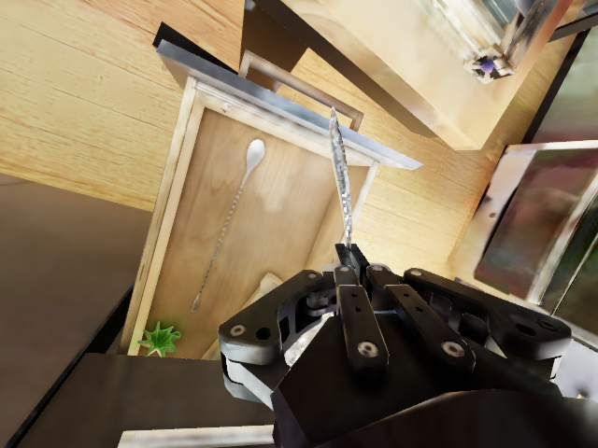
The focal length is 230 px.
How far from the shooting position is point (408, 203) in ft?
3.988

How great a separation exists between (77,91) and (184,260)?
802mm

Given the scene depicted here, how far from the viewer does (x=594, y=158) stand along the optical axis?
2.955 ft

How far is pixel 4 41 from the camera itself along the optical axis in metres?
0.671

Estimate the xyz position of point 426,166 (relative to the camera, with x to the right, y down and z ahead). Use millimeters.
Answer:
(655, -295, 1186)

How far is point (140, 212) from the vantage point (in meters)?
0.751

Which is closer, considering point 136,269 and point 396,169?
point 136,269

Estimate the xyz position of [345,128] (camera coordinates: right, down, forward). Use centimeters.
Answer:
(5.4, -11.2, 26.9)

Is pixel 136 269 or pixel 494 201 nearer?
pixel 136 269

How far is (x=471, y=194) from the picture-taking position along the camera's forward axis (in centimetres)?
132.0

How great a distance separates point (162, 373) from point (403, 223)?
1.220 metres

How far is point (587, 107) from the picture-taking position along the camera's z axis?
1.044 metres

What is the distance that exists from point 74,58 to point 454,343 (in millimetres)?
1135

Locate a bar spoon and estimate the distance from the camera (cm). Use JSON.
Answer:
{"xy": [256, 150], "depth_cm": 36.4}

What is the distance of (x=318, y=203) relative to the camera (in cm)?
42.0

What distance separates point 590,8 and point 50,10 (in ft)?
7.259

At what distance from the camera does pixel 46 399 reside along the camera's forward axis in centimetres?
22.0

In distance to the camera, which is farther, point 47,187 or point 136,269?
point 47,187
